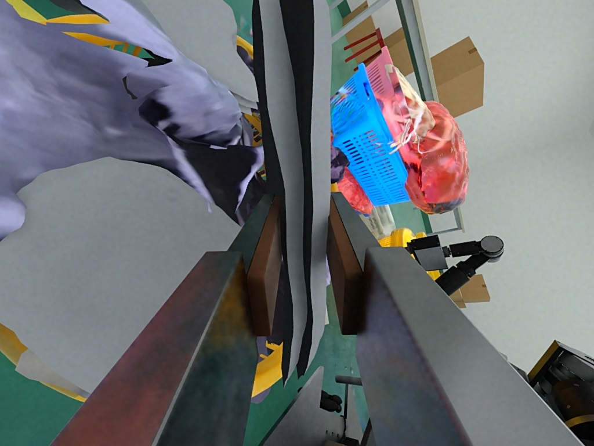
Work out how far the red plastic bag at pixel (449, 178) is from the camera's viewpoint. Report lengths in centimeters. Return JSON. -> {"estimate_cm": 73.4}
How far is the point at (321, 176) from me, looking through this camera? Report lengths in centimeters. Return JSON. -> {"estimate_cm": 5.6}
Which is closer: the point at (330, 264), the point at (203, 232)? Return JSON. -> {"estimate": "point at (330, 264)"}
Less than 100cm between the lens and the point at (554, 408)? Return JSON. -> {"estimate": true}
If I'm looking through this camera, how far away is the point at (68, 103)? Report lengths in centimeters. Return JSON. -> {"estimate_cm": 14.6}
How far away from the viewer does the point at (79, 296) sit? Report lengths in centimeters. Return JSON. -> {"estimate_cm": 11.6}
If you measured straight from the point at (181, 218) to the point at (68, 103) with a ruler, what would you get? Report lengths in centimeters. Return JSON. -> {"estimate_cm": 9.7}
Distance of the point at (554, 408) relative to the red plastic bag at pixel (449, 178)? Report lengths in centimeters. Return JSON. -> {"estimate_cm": 61.0}
